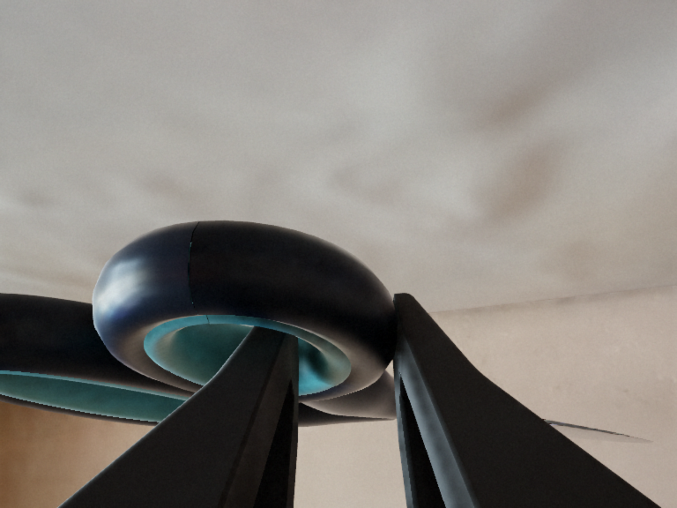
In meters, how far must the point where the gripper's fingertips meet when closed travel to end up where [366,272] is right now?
0.026

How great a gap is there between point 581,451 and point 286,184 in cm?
41.3

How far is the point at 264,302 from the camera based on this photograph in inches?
3.31

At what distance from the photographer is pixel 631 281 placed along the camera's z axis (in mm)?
621

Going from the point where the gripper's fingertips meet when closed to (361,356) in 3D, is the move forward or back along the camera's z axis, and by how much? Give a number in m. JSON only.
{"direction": "back", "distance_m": 0.018}

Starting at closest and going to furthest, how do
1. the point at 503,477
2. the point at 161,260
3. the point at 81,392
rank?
the point at 503,477
the point at 161,260
the point at 81,392

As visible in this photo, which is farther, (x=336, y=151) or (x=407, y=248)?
(x=407, y=248)

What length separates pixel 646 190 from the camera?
46.4cm

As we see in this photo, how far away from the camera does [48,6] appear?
1.037ft

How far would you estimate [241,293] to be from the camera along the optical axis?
8.3 centimetres

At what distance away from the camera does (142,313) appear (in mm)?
87

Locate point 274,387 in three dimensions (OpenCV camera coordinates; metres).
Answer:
(-0.009, 0.018, 0.088)

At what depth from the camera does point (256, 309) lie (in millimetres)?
85

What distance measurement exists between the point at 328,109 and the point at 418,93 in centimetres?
5.4

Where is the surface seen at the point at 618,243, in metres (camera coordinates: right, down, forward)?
(0.233, -0.008, 0.546)

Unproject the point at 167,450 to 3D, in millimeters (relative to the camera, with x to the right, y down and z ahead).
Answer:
(-18, 20, 67)

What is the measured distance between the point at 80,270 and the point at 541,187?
1.393 feet

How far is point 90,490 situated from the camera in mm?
61

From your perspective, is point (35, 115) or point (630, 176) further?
point (630, 176)

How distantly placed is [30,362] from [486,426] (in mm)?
77

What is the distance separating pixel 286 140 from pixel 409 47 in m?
0.114

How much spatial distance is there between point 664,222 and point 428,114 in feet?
0.810

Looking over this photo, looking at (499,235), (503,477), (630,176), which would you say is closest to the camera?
(503,477)

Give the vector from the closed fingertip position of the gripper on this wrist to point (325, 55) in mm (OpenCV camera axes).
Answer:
(-8, -116, 223)

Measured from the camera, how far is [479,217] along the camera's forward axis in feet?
1.627

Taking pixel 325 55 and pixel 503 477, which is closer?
pixel 503 477

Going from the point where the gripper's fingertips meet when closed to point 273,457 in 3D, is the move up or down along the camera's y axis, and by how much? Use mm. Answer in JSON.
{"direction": "down", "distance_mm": 20}
